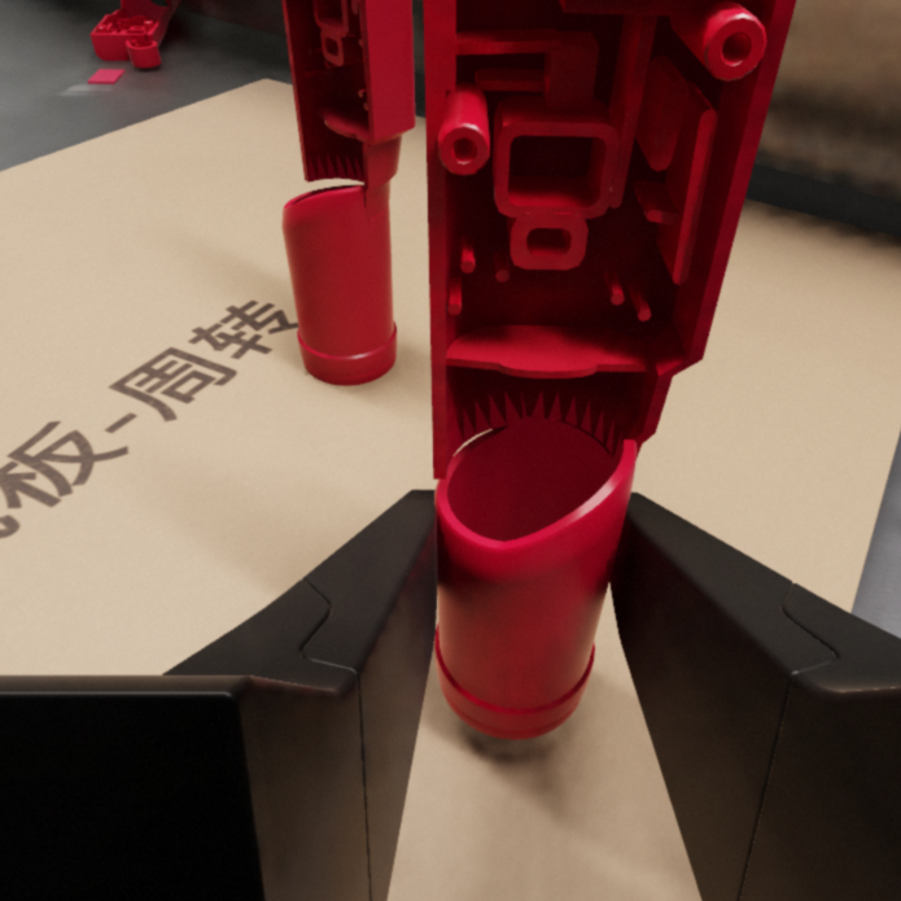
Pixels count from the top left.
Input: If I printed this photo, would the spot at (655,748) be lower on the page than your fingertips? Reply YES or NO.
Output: YES.
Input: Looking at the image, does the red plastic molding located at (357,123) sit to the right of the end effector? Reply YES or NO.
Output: NO.
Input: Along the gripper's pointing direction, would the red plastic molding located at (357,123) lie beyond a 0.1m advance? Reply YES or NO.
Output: NO.
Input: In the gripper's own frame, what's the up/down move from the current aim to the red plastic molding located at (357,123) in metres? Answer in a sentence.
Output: Relative to where the jaws point in the wrist view, the red plastic molding located at (357,123) is 0.056m up.
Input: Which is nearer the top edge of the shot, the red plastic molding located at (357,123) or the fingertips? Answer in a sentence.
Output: The red plastic molding located at (357,123) is closer to the top edge than the fingertips.
